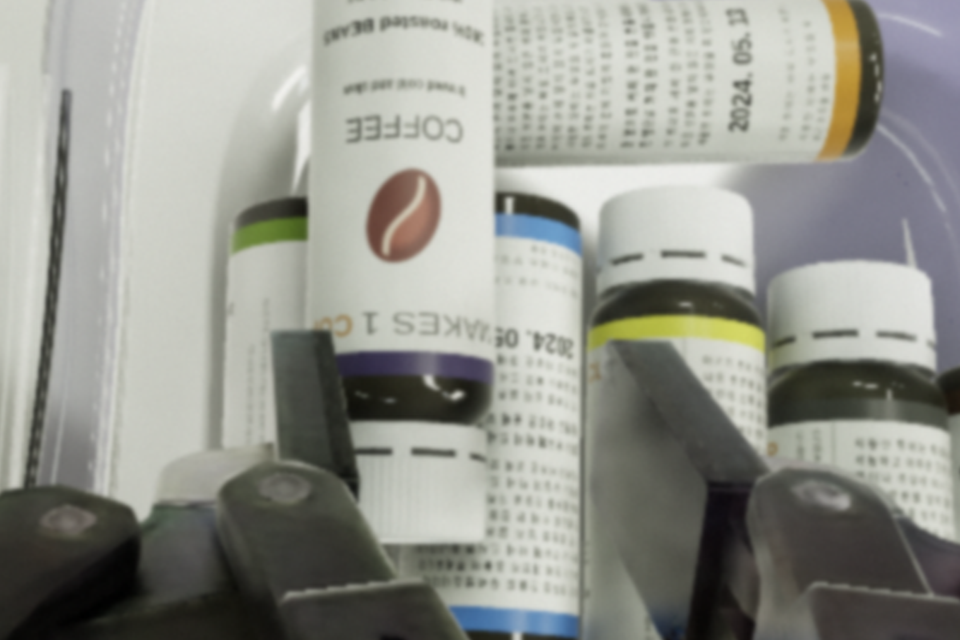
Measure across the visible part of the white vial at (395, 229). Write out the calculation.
Real span ≈ 2.3 cm
Endpoints: (307, 229), (493, 229)
Span in pixels = 493 - 307 = 186 px
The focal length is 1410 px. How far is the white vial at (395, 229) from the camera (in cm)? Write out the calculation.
Distance = focal length · real span / span in pixels = 1410 · 2.3 / 186 = 17.4 cm
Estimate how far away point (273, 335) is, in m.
0.162
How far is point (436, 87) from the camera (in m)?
0.174
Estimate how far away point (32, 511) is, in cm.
11.8
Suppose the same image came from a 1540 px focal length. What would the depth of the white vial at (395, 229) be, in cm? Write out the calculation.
Distance = focal length · real span / span in pixels = 1540 · 2.3 / 186 = 19.0 cm
